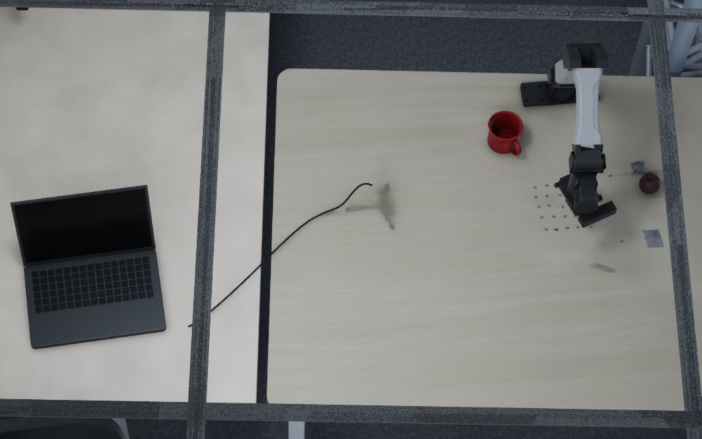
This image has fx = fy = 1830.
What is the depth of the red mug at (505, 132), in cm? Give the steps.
Physical span ≈ 10.9 cm
Edge pixels: (504, 154), (506, 111)
Span in the image = sqrt((506 - 504)^2 + (154 - 111)^2) = 43 px
Distance = focal length * physical span / span in the image = 1830 * 10.9 / 43 = 463.9 cm
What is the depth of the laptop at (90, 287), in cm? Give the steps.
Physical span ≈ 35.2 cm
Edge pixels: (78, 193), (98, 340)
Span in the image = sqrt((98 - 78)^2 + (340 - 193)^2) = 148 px
Distance = focal length * physical span / span in the image = 1830 * 35.2 / 148 = 435.2 cm
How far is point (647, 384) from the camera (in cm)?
431.3
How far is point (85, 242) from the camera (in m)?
4.379
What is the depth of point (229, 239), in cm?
447.2
